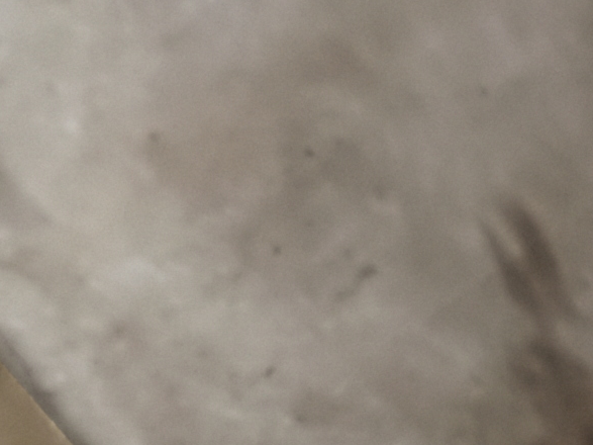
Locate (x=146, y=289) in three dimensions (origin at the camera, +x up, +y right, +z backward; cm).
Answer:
(-2.0, -4.5, -26.6)

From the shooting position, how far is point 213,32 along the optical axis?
0.880 feet

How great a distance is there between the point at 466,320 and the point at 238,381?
0.073 meters

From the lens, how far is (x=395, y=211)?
0.277 meters

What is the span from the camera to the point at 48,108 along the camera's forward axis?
26.2 cm

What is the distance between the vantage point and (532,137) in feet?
0.926

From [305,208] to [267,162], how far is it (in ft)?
0.060

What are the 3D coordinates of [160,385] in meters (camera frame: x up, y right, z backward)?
(-0.050, -0.042, -0.267)

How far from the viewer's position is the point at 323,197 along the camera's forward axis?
273 millimetres

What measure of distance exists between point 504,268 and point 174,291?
0.103 m

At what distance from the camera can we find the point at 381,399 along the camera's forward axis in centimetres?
27.7

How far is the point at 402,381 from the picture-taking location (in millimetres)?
278

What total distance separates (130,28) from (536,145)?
130mm

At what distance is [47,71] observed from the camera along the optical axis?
26.1cm

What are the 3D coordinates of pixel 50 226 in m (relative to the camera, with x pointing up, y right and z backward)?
(-0.001, -0.074, -0.262)

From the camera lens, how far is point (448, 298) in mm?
279
